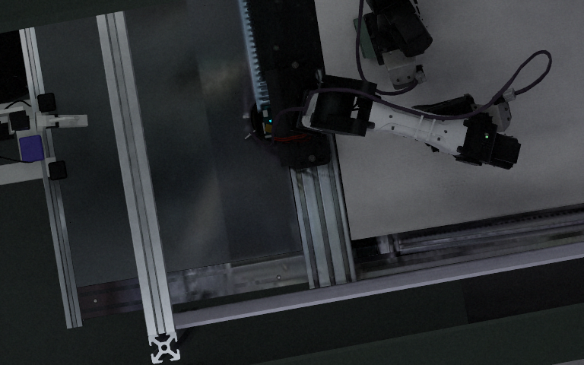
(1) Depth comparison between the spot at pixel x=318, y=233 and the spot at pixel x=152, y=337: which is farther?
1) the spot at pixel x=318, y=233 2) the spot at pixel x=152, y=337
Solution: 1
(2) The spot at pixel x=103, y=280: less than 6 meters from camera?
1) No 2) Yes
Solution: 2
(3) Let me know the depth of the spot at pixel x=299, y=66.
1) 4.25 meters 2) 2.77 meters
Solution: 1
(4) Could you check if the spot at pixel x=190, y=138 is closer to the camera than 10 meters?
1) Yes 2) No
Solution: 1
